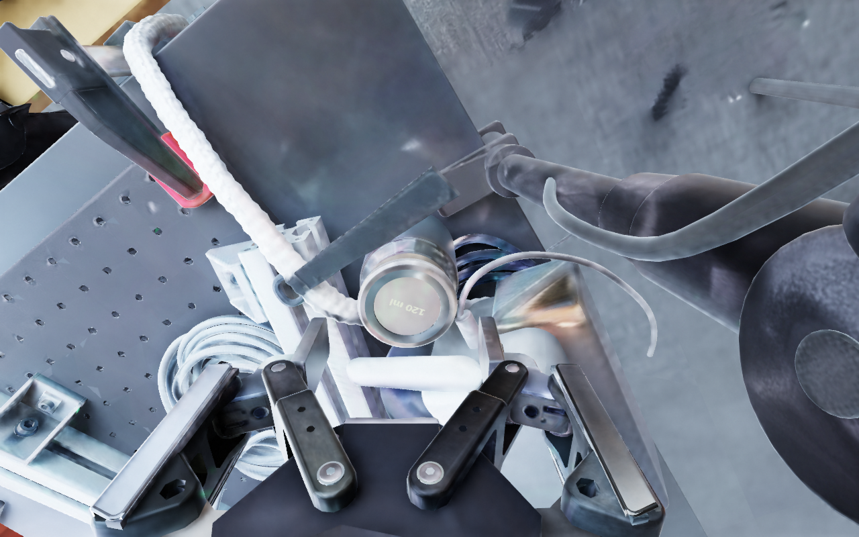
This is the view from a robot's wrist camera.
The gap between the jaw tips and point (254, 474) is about 9.0 in.
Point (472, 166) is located 4.3 in from the end effector's fingertips.
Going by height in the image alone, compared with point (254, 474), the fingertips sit higher.
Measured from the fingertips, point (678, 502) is 15.2 in away.
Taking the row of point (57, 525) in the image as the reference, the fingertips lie above it.
